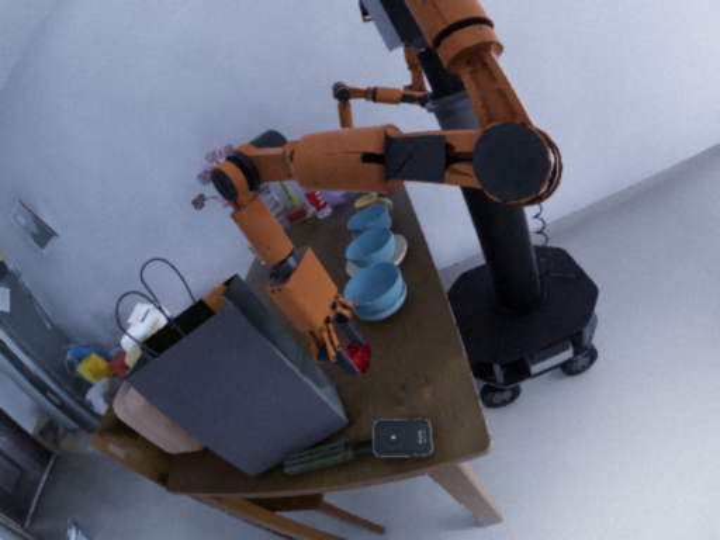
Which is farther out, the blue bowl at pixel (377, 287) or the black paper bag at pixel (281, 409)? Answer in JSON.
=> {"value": "blue bowl"}
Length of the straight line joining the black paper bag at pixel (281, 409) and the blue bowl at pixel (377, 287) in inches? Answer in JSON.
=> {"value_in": 16.0}
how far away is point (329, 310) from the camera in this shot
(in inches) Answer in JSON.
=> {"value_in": 18.6}
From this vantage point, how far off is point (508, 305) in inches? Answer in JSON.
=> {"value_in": 38.8}
